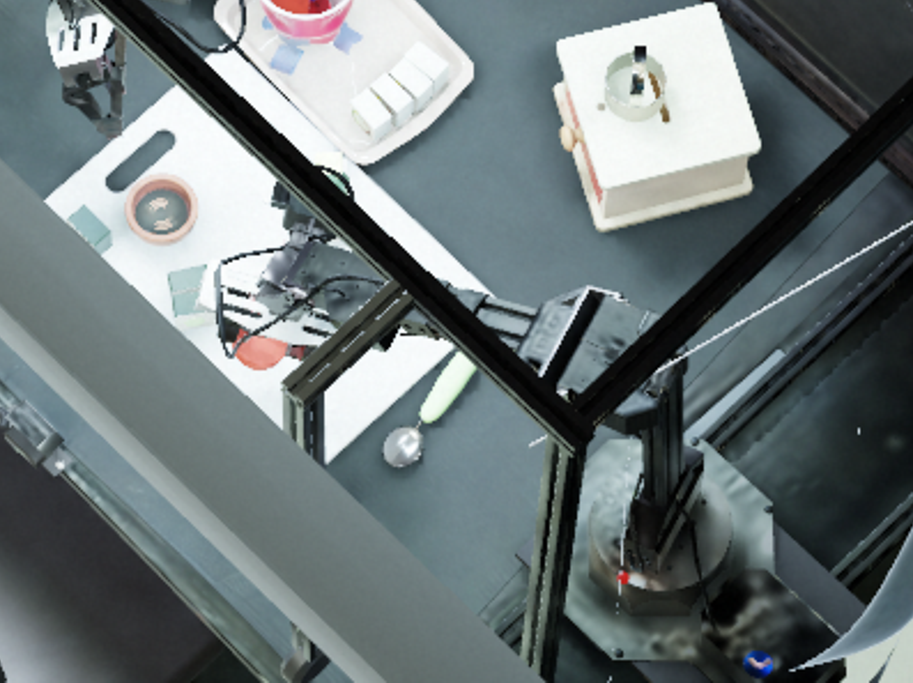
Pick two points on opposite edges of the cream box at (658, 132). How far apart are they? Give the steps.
True span ≈ 18.2 cm
Endpoints: (630, 23), (679, 211)
Apparent span = √((679 − 630)² + (211 − 23)²) = 194 px
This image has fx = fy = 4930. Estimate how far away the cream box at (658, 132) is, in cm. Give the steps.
Depth = focal length × true span ÷ apparent span = 4930 × 18.2 ÷ 194 = 462.5 cm
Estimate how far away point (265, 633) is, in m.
4.367
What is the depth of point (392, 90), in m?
4.525
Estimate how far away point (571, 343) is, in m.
4.024
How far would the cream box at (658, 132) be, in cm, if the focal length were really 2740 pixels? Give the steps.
Depth = focal length × true span ÷ apparent span = 2740 × 18.2 ÷ 194 = 257.1 cm
